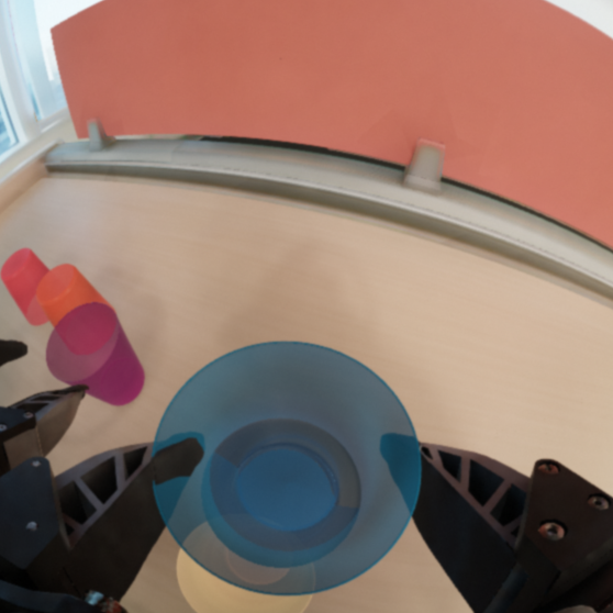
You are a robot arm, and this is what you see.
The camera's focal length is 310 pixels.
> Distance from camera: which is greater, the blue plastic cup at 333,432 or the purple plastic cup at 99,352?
The purple plastic cup
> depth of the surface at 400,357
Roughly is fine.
Approximately 0.30 metres
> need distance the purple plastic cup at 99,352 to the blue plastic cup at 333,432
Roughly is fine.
Approximately 0.25 metres
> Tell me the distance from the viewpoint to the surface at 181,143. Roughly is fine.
Approximately 0.50 metres
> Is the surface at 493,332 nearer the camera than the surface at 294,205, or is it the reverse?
The surface at 493,332
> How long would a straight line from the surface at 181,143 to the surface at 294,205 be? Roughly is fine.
Approximately 0.27 metres
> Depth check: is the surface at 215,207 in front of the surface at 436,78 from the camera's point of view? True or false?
False
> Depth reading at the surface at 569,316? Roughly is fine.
Approximately 0.34 metres
